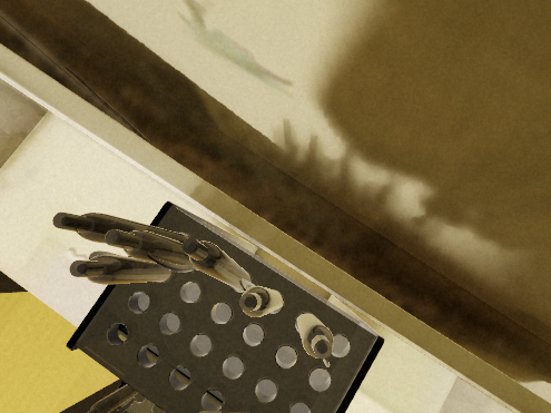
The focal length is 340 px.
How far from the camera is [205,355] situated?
0.178 m

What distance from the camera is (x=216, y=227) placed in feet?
0.943

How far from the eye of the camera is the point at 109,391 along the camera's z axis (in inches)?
25.30

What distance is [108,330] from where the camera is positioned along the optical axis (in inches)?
7.33

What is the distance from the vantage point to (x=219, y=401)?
211 mm

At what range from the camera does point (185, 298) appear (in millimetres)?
191

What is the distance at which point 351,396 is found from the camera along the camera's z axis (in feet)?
0.540

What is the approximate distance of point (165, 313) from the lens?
0.185m

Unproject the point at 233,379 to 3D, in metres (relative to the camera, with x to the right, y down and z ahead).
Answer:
(-0.020, 0.091, 0.175)

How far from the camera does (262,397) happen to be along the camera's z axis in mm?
176
